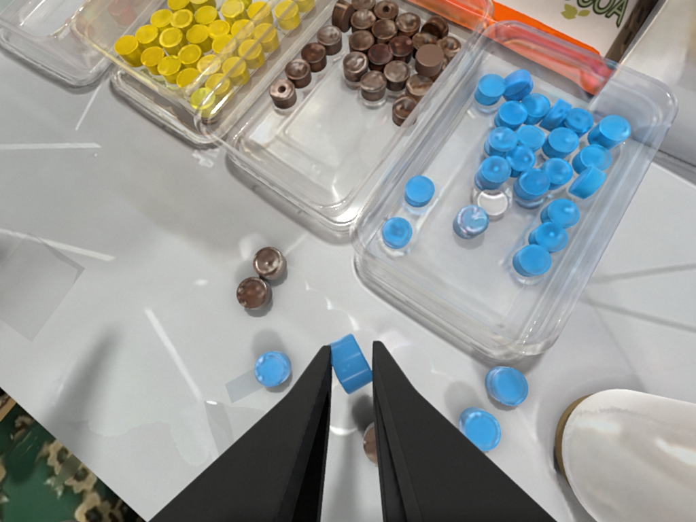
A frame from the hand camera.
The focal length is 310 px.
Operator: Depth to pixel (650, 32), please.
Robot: 20.5 centimetres
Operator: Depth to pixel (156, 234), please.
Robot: 21.7 centimetres
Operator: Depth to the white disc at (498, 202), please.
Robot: 19.9 centimetres
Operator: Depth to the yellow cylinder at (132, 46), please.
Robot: 23.8 centimetres
